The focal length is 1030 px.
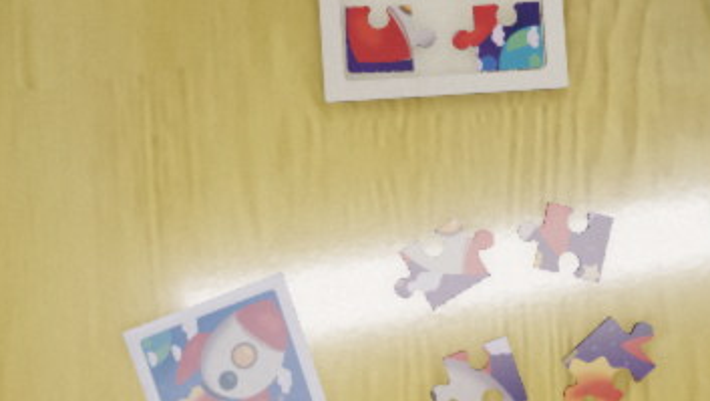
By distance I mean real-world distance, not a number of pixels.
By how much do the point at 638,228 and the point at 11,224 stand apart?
0.284 metres

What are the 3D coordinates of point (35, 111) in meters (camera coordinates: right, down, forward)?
(-0.146, -0.040, 0.470)

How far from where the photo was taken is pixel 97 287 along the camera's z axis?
46.9 cm

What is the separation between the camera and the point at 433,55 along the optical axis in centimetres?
46.4

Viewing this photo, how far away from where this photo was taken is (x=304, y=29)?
468 mm

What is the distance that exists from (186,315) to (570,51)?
0.693ft

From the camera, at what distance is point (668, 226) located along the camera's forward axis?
0.465m

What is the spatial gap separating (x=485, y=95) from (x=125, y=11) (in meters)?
0.169

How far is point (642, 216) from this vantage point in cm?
46.5

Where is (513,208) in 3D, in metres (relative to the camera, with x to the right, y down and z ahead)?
(0.072, 0.004, 0.466)

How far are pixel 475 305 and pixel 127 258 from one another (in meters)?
0.159

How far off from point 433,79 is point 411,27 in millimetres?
26

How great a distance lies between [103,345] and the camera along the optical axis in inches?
18.44

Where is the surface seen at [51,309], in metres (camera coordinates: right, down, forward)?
(-0.137, 0.049, 0.469)

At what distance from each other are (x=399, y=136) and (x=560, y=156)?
0.242ft

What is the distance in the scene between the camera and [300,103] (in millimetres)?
468

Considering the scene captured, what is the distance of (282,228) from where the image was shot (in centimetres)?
46.8

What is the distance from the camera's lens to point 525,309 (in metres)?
0.465
